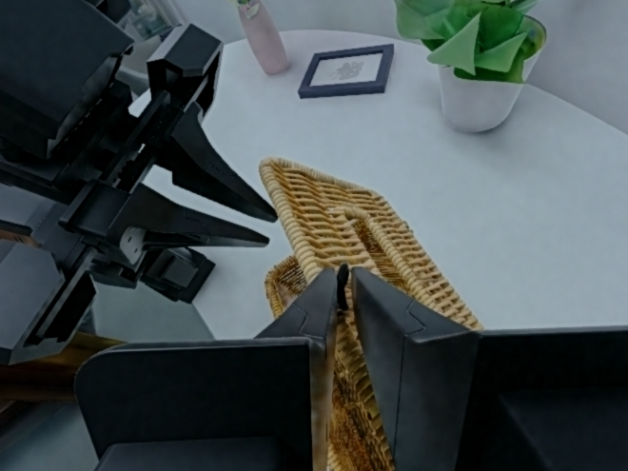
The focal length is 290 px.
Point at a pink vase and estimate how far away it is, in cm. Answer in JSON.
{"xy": [258, 36], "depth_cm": 52.9}
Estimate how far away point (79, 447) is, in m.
1.085
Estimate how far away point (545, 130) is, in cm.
36.4
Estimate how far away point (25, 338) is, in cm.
10.4
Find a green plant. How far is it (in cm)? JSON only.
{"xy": [462, 42], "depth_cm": 25.8}
